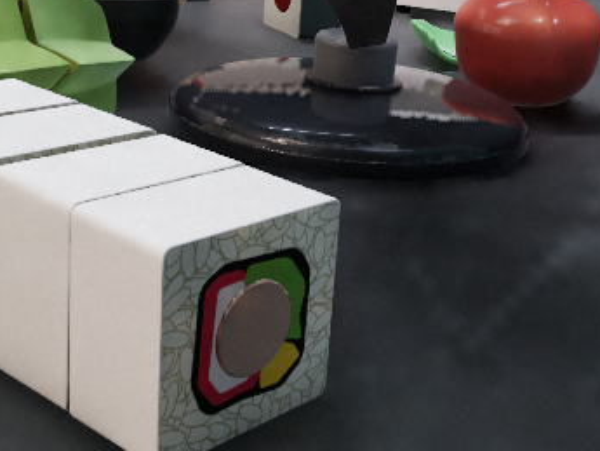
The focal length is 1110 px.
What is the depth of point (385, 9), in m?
0.315
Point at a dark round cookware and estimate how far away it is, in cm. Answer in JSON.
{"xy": [444, 134], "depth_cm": 31.6}
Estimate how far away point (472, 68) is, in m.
0.398
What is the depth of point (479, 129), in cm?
32.6
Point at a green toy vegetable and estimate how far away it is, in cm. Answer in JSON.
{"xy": [442, 37], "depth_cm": 49.7}
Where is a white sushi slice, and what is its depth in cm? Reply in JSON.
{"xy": [42, 343], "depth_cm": 17.6}
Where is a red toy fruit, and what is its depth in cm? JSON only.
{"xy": [505, 39], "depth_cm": 38.4}
